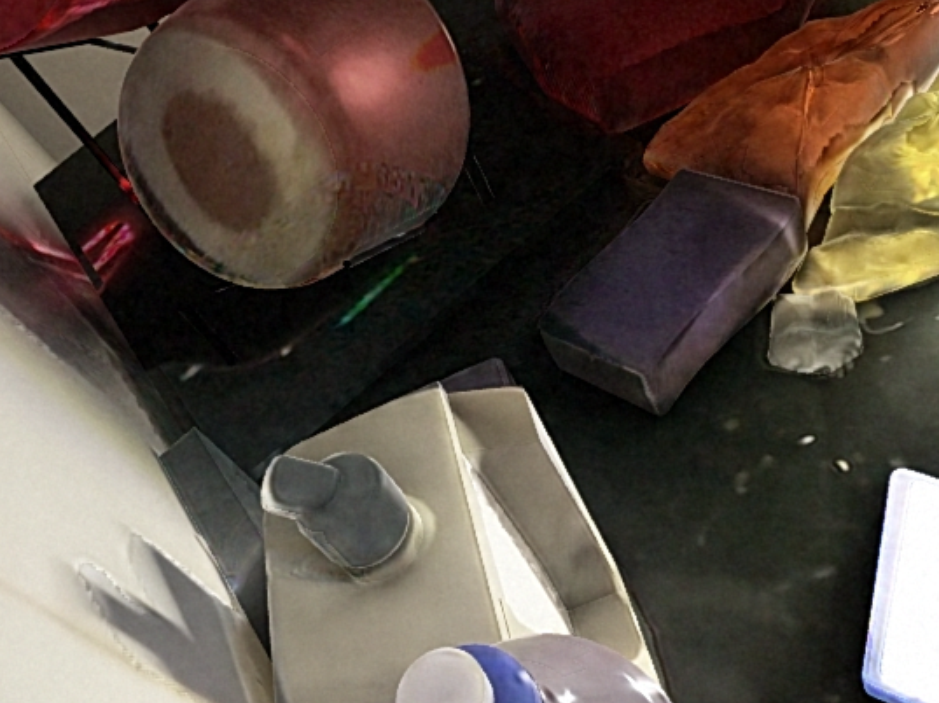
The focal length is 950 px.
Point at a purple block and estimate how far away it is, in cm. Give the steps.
Pixel: (646, 326)
Edges: (587, 381), (764, 188)
Span in pixels = sqrt((764 - 587)^2 + (381 - 188)^2) = 262 px
Actual span ≈ 12.2 cm
Depth = focal length * actual span / span in pixels = 950 * 12.2 / 262 = 44.2 cm
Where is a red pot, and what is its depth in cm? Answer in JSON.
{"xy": [289, 44], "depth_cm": 37.8}
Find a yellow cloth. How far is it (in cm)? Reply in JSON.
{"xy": [932, 161], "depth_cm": 41.2}
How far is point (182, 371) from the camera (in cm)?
60.1
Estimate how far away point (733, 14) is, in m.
0.515
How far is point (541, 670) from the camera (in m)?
0.175
